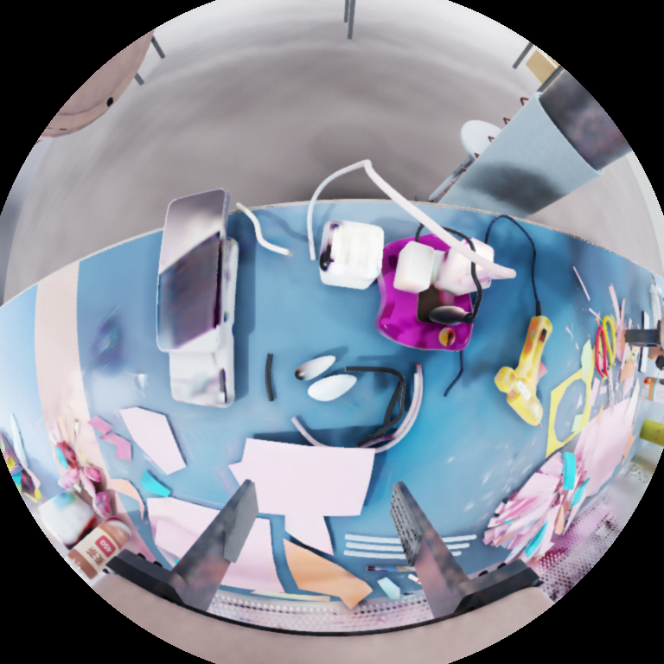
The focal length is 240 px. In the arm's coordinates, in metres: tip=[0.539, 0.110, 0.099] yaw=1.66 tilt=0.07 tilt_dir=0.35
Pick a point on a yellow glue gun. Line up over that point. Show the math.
Yellow glue gun: pixel (520, 391)
Going straight down, the gripper lands at: (325, 435)
Error right in the image ≈ 0.212 m
Error up in the image ≈ 0.037 m
Image right, in the arm's axes = (cos(yaw), sin(yaw)) = (cos(1.66), sin(1.66)) = (-0.089, 0.996)
Image up, in the arm's axes = (-sin(yaw), cos(yaw)) = (-0.996, -0.089)
Move = error right * image right + error up * image up = 0.212 * (-0.089, 0.996) + 0.037 * (-0.996, -0.089) = (-0.056, 0.208) m
Target = tip + move = (0.539, 0.110) + (-0.056, 0.208) = (0.483, 0.318) m
Length of the move = sqrt((-0.056)^2 + 0.208^2) = 0.215 m
Lined up before the move (within 0.02 m)? 0.215 >= 0.02, so no
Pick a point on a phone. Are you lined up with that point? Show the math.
Phone: pixel (202, 280)
Going straight down, the gripper lands at: (325, 435)
Error right in the image ≈ -0.108 m
Error up in the image ≈ 0.148 m
Image right, in the arm's axes = (cos(yaw), sin(yaw)) = (cos(1.66), sin(1.66)) = (-0.089, 0.996)
Image up, in the arm's axes = (-sin(yaw), cos(yaw)) = (-0.996, -0.089)
Move = error right * image right + error up * image up = -0.108 * (-0.089, 0.996) + 0.148 * (-0.996, -0.089) = (-0.138, -0.121) m
Target = tip + move = (0.539, 0.110) + (-0.138, -0.121) = (0.401, -0.011) m
Length of the move = sqrt((-0.138)^2 + (-0.121)^2) = 0.184 m
Lined up (within 0.02 m)? 0.184 >= 0.02, so no
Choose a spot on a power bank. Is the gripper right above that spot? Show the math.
Power bank: pixel (194, 369)
Going straight down, the gripper lands at: (325, 435)
Error right in the image ≈ -0.123 m
Error up in the image ≈ 0.067 m
Image right, in the arm's axes = (cos(yaw), sin(yaw)) = (cos(1.66), sin(1.66)) = (-0.089, 0.996)
Image up, in the arm's axes = (-sin(yaw), cos(yaw)) = (-0.996, -0.089)
Move = error right * image right + error up * image up = -0.123 * (-0.089, 0.996) + 0.067 * (-0.996, -0.089) = (-0.056, -0.128) m
Target = tip + move = (0.539, 0.110) + (-0.056, -0.128) = (0.483, -0.018) m
Length of the move = sqrt((-0.056)^2 + (-0.128)^2) = 0.140 m
Lined up (within 0.02 m)? 0.140 >= 0.02, so no
